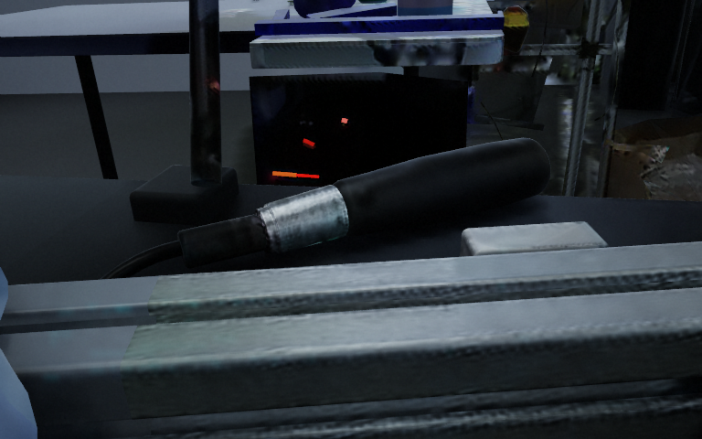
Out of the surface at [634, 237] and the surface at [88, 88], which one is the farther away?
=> the surface at [88, 88]
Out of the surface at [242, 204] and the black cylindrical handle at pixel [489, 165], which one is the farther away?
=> the surface at [242, 204]
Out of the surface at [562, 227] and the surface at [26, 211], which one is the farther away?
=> the surface at [26, 211]
